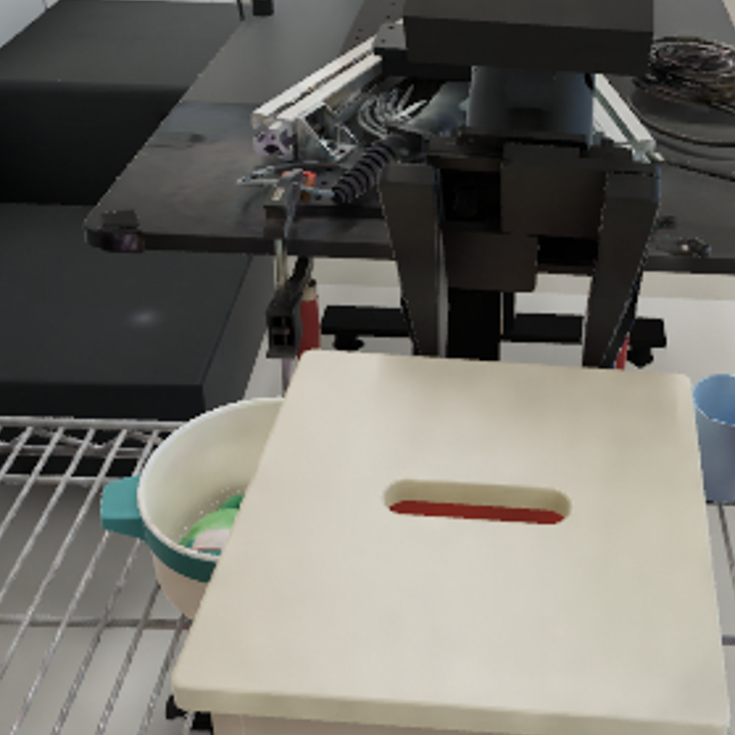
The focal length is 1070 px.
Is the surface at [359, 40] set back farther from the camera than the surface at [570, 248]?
Yep
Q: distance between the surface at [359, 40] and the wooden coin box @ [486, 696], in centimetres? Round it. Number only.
99
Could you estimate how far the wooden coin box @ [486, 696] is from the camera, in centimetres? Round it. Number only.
30
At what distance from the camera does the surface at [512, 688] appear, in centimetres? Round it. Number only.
30
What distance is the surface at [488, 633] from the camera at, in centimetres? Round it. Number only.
32
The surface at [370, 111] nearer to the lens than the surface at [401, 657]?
Nope
